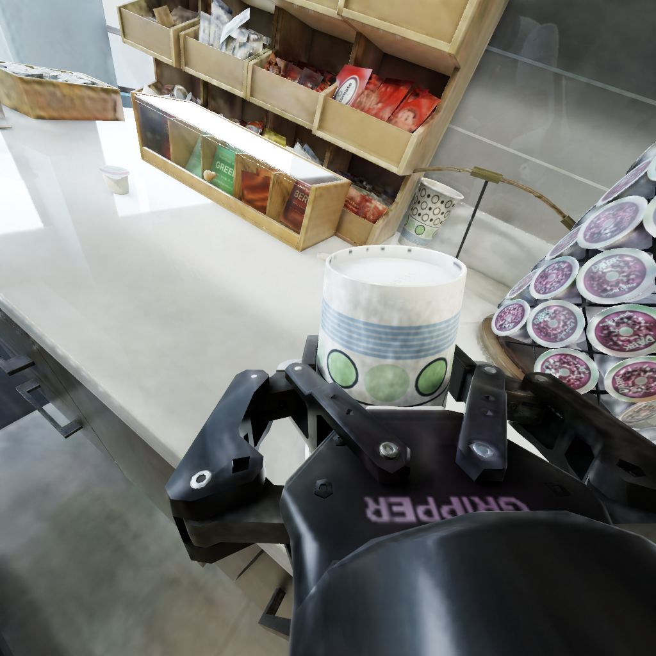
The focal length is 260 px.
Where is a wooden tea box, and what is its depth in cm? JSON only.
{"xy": [290, 182], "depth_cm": 35.1}
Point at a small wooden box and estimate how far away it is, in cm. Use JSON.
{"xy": [75, 97], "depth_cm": 49.4}
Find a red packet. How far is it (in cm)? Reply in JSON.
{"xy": [423, 107], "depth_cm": 35.8}
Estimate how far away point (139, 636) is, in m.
0.624
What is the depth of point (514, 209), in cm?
49.7
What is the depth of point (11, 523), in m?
0.690
